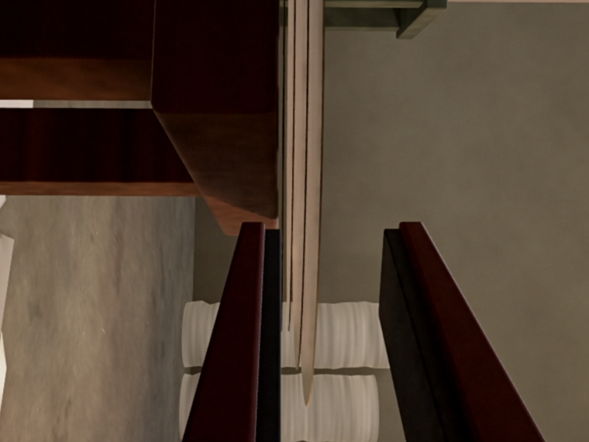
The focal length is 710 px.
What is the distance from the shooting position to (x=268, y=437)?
8.4cm

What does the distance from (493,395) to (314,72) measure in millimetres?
107

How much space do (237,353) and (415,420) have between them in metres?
0.028

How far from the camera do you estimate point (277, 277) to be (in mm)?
116

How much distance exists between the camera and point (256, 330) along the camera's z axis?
0.102 m

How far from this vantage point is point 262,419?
87mm

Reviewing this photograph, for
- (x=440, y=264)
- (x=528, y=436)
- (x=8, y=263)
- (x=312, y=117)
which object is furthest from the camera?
(x=8, y=263)

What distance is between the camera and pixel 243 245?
0.407 feet

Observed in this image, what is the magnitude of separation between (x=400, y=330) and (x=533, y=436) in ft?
0.111

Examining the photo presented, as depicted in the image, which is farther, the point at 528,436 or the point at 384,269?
the point at 384,269

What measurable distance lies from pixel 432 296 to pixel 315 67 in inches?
3.22

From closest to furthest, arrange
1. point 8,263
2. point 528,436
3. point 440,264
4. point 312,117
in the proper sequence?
point 528,436, point 440,264, point 312,117, point 8,263

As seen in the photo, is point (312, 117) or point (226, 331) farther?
point (312, 117)

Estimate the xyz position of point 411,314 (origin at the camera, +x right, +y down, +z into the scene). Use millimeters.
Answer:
(17, 14, 107)

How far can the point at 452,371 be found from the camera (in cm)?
9.4

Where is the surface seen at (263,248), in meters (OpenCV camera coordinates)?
(-0.005, 0.005, 0.125)

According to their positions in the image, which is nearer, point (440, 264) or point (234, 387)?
point (234, 387)

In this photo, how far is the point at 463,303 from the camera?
10.8 centimetres

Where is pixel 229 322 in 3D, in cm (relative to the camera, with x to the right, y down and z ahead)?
(-0.9, 1.5, 10.3)

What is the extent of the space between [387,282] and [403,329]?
17mm

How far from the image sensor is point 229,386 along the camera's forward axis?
9.1 cm

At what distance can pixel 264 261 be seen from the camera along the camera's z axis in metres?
0.121
